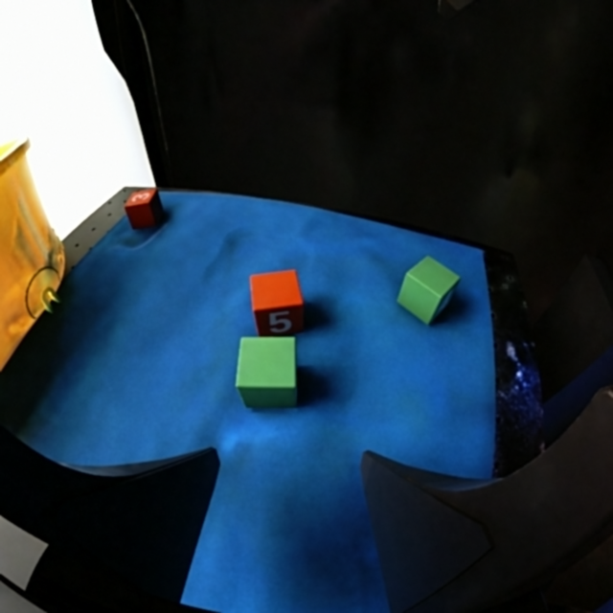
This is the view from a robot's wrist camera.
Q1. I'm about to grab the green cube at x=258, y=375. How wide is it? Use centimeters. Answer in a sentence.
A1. The green cube at x=258, y=375 is roughly 3.0 cm across.

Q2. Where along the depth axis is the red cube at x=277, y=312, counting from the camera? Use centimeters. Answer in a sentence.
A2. Relative to the camera, the red cube at x=277, y=312 sits at a depth of 18.0 cm.

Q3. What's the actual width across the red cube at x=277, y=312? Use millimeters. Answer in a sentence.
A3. Measured across, the red cube at x=277, y=312 comes to 29 mm.

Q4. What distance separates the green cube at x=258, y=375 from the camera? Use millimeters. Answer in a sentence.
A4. In this image, the depth of the green cube at x=258, y=375 is roughly 148 mm.

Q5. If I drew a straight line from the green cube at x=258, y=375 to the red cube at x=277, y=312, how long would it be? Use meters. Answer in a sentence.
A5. Going straight from the green cube at x=258, y=375 to the red cube at x=277, y=312 covers 0.045 m.

